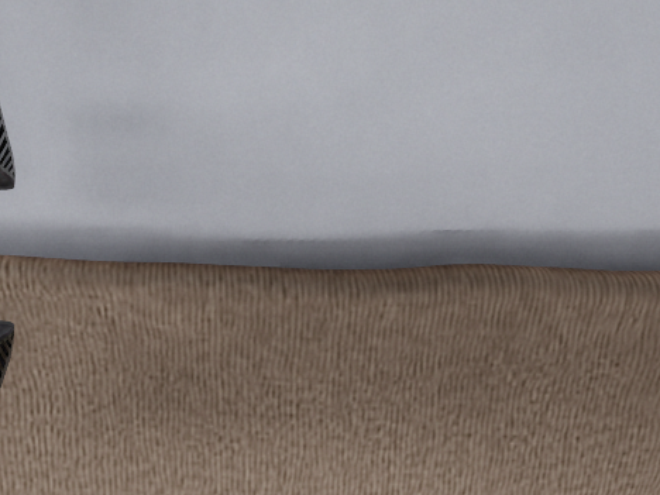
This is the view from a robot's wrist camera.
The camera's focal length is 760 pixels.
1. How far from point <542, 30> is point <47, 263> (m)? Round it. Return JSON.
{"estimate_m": 0.16}
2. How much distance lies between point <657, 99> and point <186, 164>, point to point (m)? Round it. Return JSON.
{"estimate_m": 0.14}
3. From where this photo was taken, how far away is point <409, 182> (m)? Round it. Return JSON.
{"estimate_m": 0.24}
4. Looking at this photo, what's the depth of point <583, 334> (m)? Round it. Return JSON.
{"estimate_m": 0.25}
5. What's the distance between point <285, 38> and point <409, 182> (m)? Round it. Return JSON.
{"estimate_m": 0.06}
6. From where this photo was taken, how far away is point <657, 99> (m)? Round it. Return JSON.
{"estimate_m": 0.24}
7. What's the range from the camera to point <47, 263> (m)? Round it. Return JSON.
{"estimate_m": 0.22}
